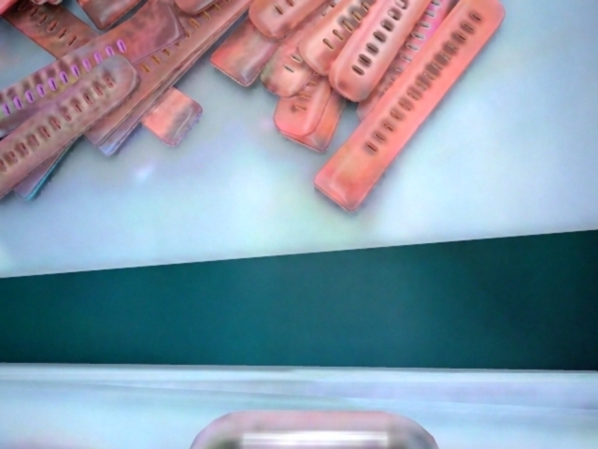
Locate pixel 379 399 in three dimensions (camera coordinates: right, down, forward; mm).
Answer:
(26, 56, 218)

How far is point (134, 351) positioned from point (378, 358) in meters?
0.091

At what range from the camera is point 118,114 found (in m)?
0.258

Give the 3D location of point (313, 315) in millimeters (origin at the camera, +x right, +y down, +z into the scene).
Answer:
(5, 34, 252)

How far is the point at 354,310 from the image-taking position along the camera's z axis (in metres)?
0.252

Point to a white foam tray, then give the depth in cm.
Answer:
(540, 390), 21.7 cm

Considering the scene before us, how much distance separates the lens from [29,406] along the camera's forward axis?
0.691 ft

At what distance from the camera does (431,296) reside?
0.824 feet

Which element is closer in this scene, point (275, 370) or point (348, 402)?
point (348, 402)

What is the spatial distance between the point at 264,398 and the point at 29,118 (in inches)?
5.56

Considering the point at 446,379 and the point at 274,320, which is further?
the point at 274,320

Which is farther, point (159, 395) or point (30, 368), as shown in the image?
point (30, 368)

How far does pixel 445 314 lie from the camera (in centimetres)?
25.0

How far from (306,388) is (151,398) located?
0.162 ft

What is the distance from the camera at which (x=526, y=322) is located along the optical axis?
248mm

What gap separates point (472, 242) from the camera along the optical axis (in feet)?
0.833

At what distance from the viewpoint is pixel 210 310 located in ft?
0.832

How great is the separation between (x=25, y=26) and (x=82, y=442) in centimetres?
16.6
